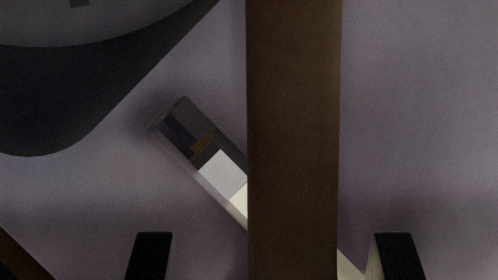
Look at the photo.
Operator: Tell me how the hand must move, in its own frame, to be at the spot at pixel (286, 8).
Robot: Measured from the fingertips in the gripper's own frame, the spot at pixel (286, 8) lies 3 mm to the right, 46 mm up and 22 mm forward.
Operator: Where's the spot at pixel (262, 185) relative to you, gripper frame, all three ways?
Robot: Go 2 mm to the left, 14 mm up and 8 mm forward.
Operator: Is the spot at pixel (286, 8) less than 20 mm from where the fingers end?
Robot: no
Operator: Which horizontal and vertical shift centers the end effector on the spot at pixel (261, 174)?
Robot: Shift 2 mm to the left and 16 mm up.
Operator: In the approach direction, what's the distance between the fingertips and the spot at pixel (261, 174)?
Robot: I'd say 9 mm.
